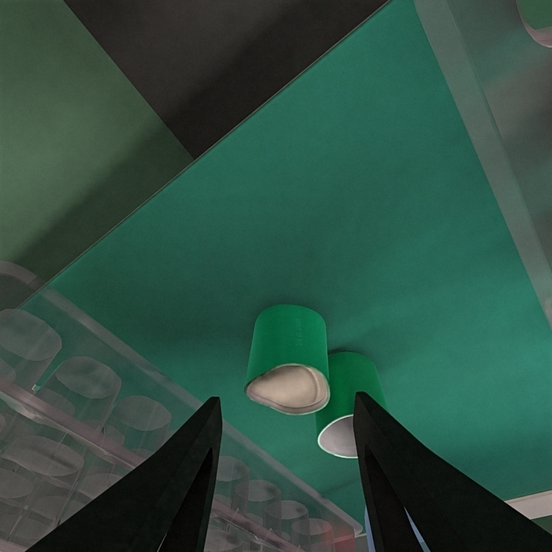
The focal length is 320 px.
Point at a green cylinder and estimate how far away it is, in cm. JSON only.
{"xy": [289, 372], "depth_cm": 11.2}
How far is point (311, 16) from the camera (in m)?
0.67
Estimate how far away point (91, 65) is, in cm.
72.8
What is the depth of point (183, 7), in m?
0.66
